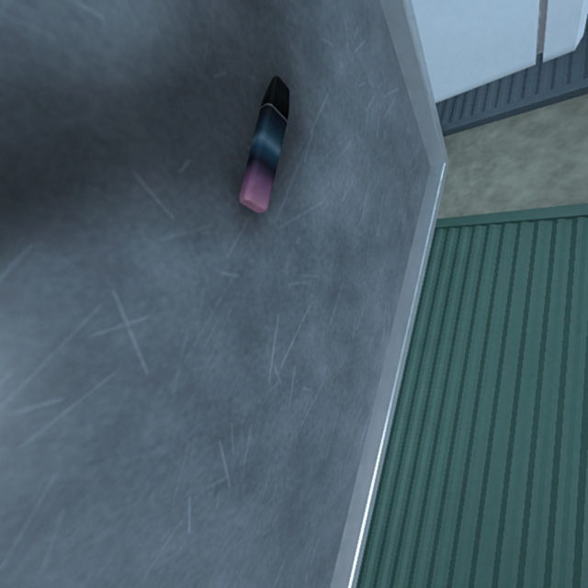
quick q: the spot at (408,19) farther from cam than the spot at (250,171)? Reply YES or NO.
YES
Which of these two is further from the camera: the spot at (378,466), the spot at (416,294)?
The farther one is the spot at (416,294).
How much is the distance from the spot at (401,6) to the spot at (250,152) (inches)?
Just about 12.0 inches.
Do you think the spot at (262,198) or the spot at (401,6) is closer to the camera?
The spot at (262,198) is closer to the camera.
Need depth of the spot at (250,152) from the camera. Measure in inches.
The depth is 6.9 inches.
